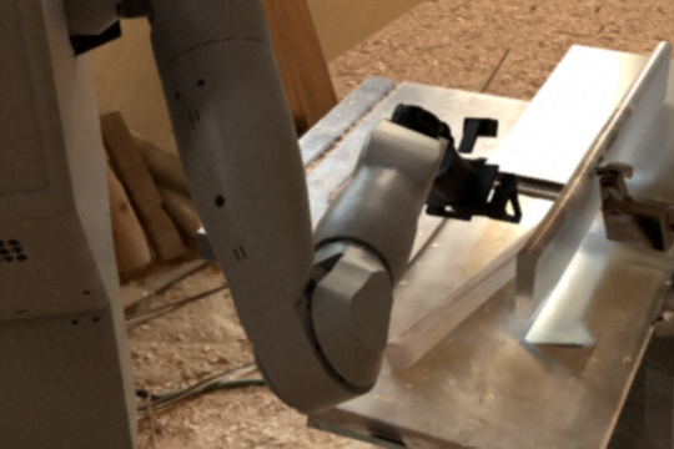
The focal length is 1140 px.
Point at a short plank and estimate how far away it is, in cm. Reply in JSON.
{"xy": [165, 243], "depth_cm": 330.6}
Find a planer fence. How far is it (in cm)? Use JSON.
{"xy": [581, 193], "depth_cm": 159.8}
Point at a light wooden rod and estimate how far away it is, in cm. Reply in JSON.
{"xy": [405, 351], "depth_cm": 143.4}
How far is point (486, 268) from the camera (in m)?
1.597
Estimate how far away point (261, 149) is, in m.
1.037
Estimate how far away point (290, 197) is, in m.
1.036
